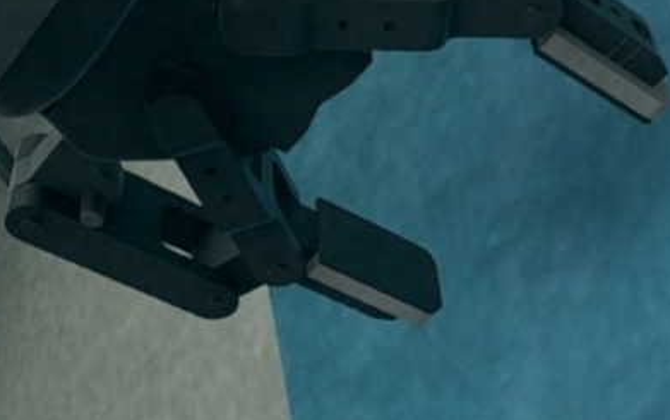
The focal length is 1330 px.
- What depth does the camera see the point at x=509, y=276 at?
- 44.2 cm
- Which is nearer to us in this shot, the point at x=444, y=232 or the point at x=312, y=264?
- the point at x=312, y=264
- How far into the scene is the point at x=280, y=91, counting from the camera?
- 28.1 cm
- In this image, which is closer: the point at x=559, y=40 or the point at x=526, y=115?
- the point at x=559, y=40
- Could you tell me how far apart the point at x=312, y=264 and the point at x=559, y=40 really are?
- 8.4 cm
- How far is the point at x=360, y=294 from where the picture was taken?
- 32.6 cm
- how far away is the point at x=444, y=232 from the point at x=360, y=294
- 15.1 cm
